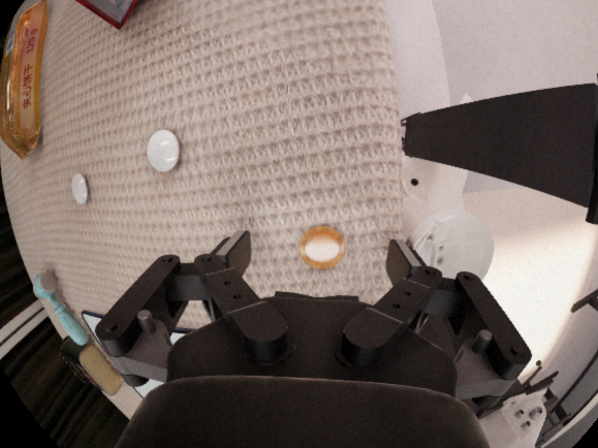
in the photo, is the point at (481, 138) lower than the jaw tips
no
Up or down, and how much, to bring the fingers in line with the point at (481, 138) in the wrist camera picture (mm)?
up by 86mm
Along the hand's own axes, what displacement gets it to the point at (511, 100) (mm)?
right by 299mm, up by 151mm, forward by 175mm
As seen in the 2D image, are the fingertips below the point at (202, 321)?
no
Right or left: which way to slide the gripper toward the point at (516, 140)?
right
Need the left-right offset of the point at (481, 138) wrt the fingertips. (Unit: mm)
right by 294mm
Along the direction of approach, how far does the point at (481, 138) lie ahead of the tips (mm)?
255mm
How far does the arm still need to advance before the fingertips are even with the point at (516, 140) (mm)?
156mm
